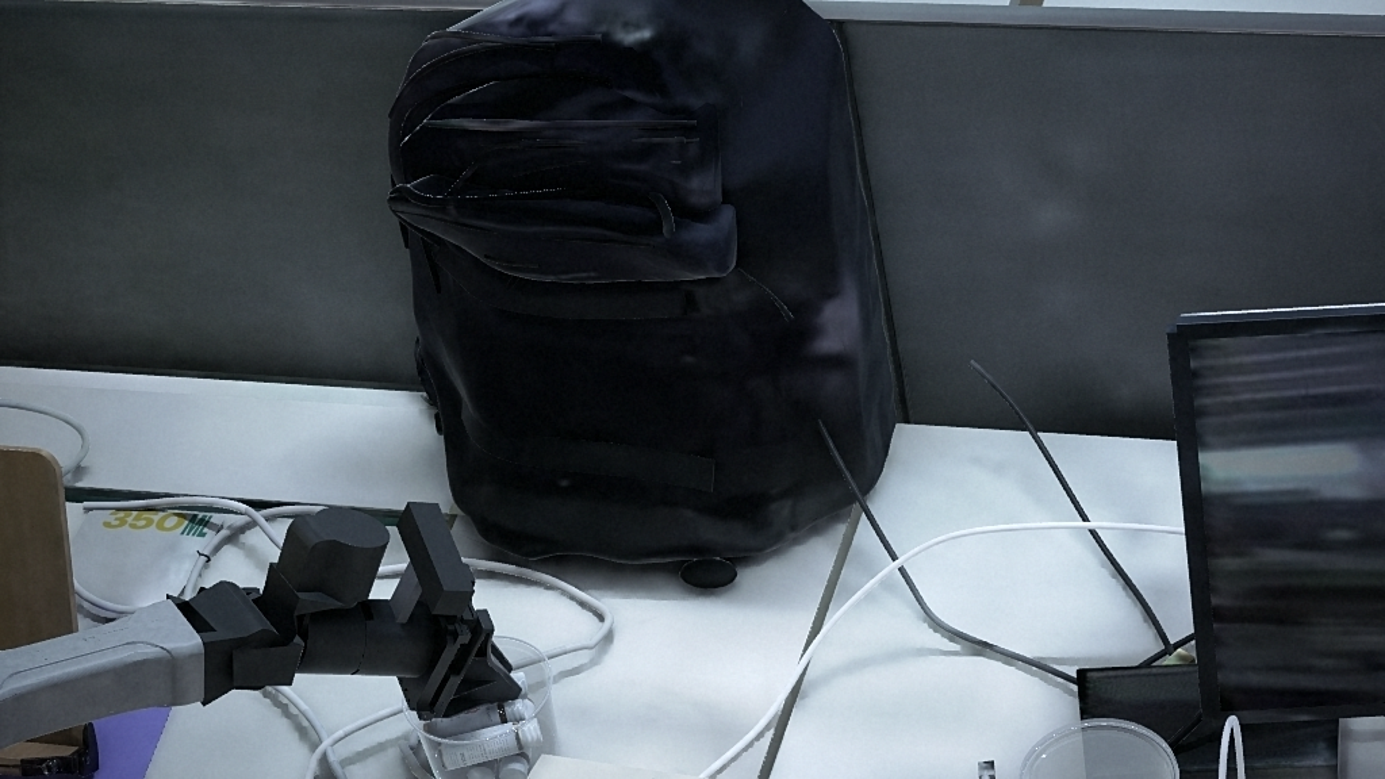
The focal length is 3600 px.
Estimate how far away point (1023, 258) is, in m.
2.861
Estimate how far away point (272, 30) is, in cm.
291.4
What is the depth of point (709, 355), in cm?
281.1
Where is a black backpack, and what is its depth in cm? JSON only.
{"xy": [668, 235], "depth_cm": 267.6}
